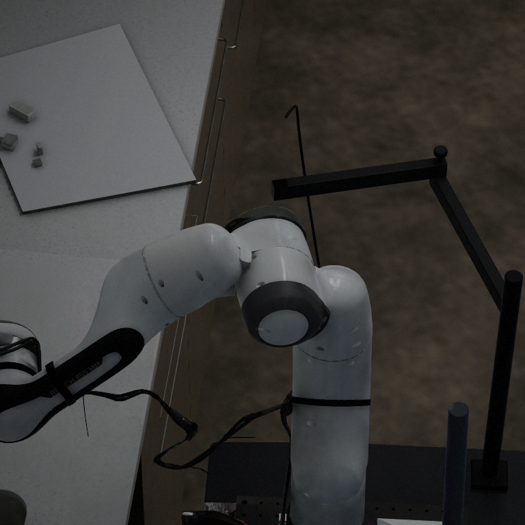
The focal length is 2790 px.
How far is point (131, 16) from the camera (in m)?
5.049
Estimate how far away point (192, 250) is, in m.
3.715
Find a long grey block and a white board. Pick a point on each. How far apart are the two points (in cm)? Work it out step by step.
Long grey block: pixel (14, 108), depth ≈ 481.7 cm
White board: pixel (101, 96), depth ≈ 487.8 cm
Gap in the image plane ≈ 14.6 cm
Depth gap = 487.8 − 481.7 = 6.1 cm
Distance = √(gap in the image plane² + depth gap²) = √(14.6² + 6.1²) = 15.8 cm
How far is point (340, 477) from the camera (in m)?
3.924
